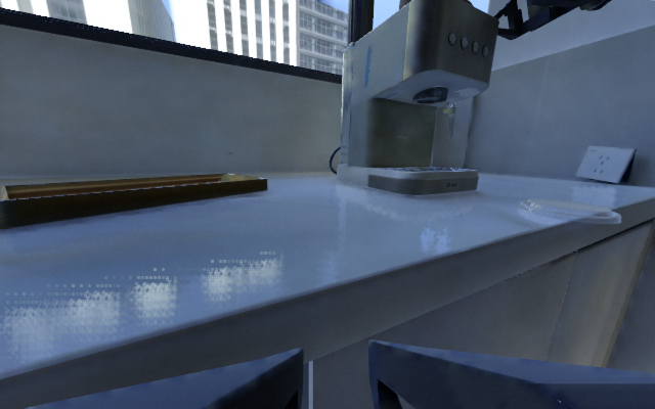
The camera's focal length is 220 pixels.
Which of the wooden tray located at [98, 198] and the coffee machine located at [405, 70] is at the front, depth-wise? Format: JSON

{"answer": "wooden tray"}

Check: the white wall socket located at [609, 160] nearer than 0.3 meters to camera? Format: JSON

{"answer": false}

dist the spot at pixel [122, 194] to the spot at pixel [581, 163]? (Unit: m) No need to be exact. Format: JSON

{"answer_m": 1.02}

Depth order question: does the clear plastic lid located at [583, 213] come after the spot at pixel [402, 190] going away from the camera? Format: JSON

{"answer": false}

